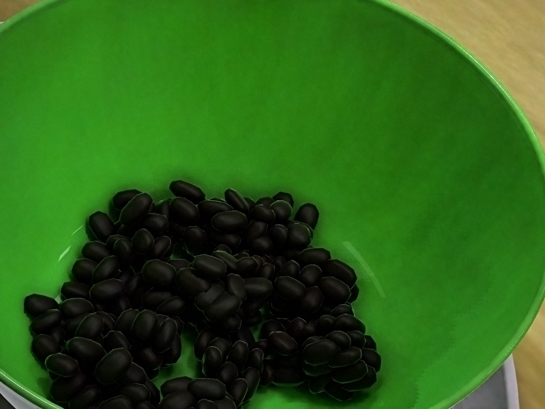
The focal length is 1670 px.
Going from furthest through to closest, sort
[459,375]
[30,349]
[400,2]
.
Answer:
[400,2]
[30,349]
[459,375]

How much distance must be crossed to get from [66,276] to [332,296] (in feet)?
0.242

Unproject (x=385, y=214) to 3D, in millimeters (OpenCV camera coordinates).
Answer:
(31, 3, 463)

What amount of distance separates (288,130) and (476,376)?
0.126 m

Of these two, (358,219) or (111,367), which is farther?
(358,219)

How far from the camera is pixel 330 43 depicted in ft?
1.501

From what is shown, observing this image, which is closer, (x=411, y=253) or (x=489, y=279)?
(x=489, y=279)

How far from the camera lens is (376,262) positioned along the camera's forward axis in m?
0.464

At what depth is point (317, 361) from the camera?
429 mm

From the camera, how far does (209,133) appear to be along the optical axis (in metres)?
0.474

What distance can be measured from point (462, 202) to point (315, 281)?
0.045 meters

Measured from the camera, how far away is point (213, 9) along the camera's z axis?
45.7 cm

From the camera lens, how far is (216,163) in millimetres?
477

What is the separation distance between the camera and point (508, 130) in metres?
0.426

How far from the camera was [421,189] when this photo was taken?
0.454m

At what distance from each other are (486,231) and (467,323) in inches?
0.98

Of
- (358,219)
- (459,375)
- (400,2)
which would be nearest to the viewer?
(459,375)

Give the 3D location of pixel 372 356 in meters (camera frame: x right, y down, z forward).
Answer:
(0.026, 0.040, 0.438)

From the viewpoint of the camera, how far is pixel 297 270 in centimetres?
45.0

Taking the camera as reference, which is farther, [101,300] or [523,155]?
[101,300]

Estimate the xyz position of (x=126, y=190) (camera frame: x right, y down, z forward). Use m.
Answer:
(-0.041, -0.004, 0.469)

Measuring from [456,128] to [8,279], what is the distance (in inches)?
4.93
